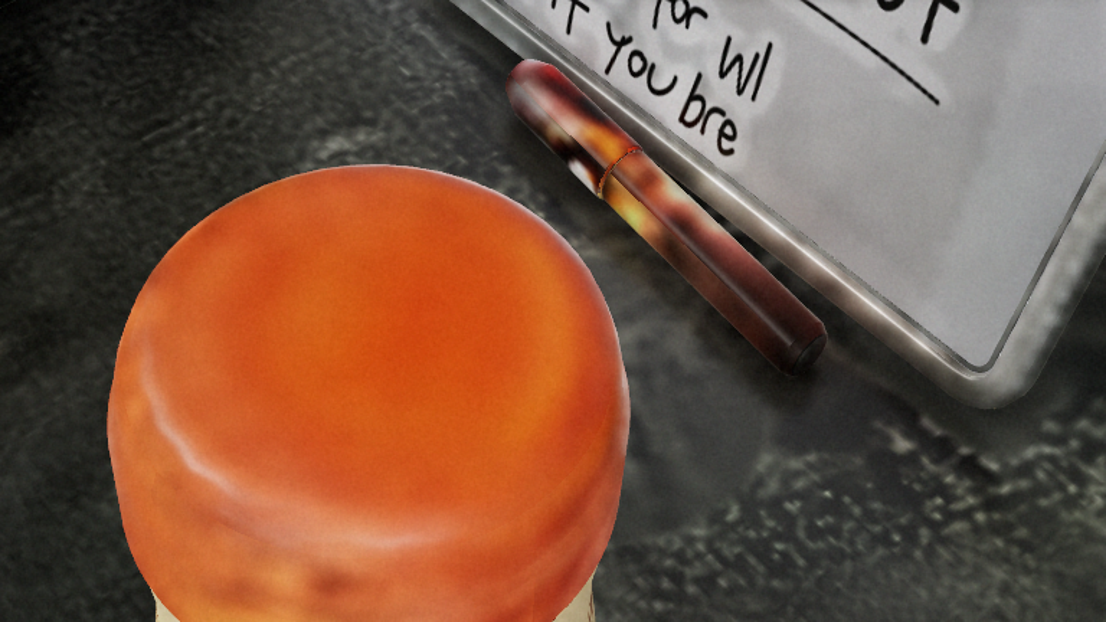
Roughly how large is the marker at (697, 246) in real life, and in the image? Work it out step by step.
Physical size ≈ 7.0 cm
Endpoints: (614, 165), (815, 361)
Size in the image = √((815 − 614)² + (361 − 165)²) = 281 px
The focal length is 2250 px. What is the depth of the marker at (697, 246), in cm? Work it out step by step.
Depth = focal length × physical size ÷ size in the image = 2250 × 7.0 ÷ 281 = 56.0 cm
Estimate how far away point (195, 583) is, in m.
0.308
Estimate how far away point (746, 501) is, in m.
0.508
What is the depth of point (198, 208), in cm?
55.3
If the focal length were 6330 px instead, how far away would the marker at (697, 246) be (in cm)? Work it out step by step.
Depth = focal length × physical size ÷ size in the image = 6330 × 7.0 ÷ 281 = 157.7 cm
